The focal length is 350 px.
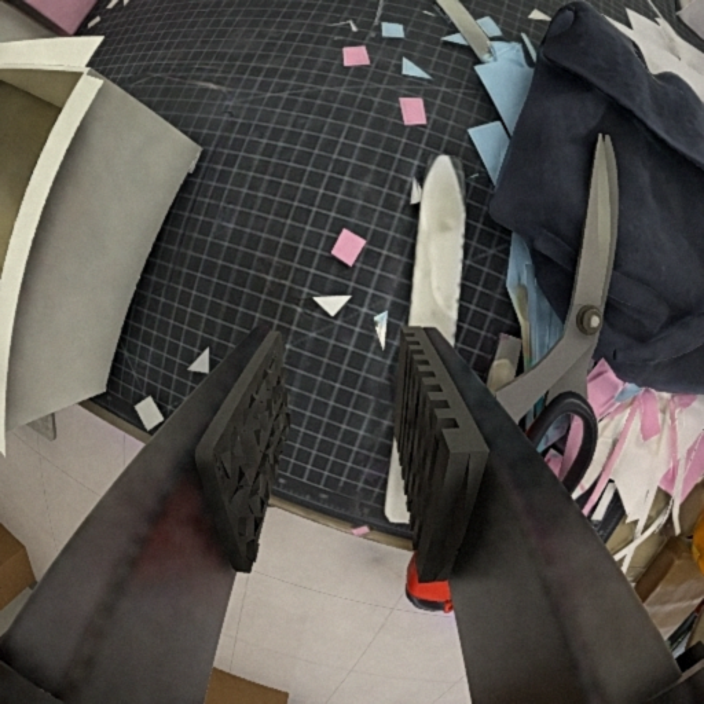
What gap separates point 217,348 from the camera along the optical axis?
0.180 metres

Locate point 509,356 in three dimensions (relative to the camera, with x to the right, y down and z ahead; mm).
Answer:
(77, 2, 160)

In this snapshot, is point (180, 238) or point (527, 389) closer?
point (527, 389)

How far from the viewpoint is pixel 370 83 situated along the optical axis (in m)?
0.151

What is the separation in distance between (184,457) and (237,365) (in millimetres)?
21

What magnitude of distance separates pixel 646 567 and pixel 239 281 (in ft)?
1.265

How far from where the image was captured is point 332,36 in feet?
0.481

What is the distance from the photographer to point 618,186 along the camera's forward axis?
4.52 inches

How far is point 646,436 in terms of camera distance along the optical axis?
158mm

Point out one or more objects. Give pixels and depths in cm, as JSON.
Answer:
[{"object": "white paper square", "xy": [150, 415], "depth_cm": 18.7}, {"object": "pink paper square", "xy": [349, 241], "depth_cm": 16.3}, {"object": "scissors", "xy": [591, 271], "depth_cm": 12.0}, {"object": "white flat strip", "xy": [426, 289], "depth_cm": 16.0}]

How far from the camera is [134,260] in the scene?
16.1 cm

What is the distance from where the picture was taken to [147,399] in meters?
0.186

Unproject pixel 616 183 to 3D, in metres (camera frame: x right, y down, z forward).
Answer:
(0.117, -0.074, 0.111)

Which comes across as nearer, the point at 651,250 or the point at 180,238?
the point at 651,250

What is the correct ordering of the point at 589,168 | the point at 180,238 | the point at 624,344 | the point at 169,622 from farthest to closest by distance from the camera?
the point at 180,238, the point at 624,344, the point at 589,168, the point at 169,622

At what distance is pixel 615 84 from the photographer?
94 millimetres

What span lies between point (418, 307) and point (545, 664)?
155mm

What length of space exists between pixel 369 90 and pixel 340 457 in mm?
200
